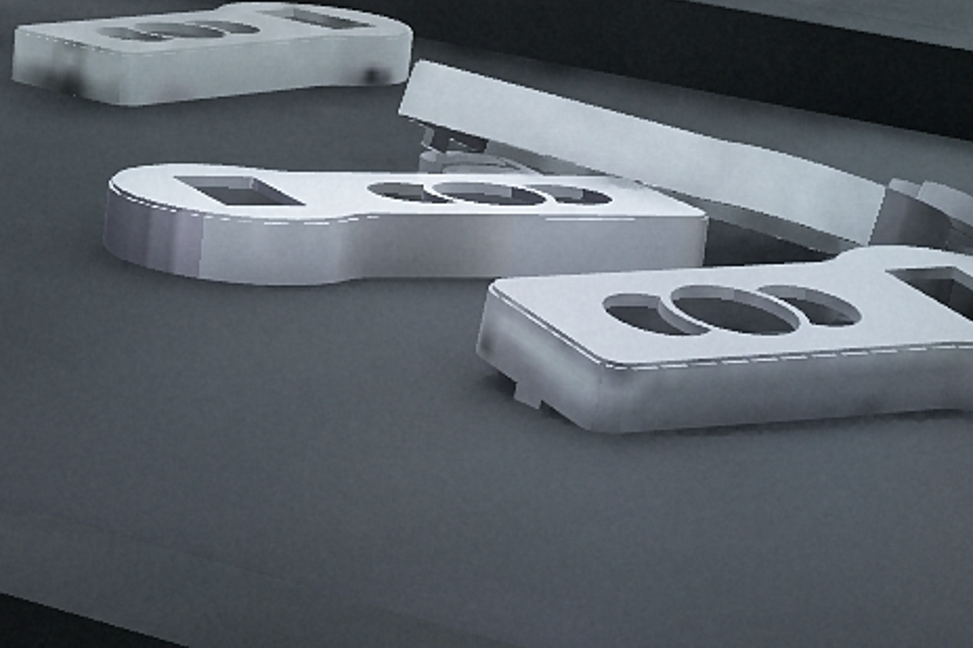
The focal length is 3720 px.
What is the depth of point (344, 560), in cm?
25.0
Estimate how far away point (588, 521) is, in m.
0.266
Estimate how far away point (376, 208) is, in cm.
34.0
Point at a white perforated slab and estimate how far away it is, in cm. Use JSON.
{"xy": [498, 118], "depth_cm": 37.4}
